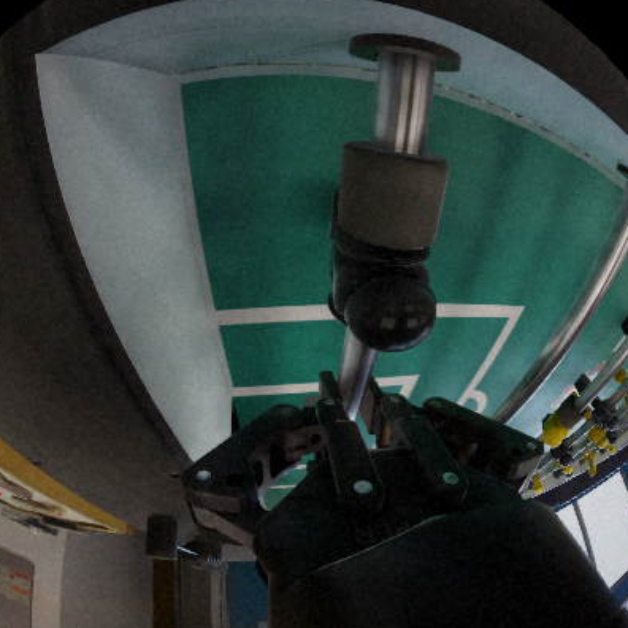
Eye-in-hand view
what's the in-plane offset to the black midfield rod at (608, 409) from the tool tip's line
Approximately 43.2 centimetres to the right and 8.5 centimetres down.
what's the in-plane offset to the foosball rod at (570, 417) from the tool tip's line
Approximately 28.4 centimetres to the right and 6.8 centimetres down.
Along the approach vector, what's the offset from the TCP to the black midfield rod at (608, 409)?
5.3 centimetres.
Determine the axial distance between the fingertips and the foosball rod at (570, 417).
Roughly 3.3 centimetres.
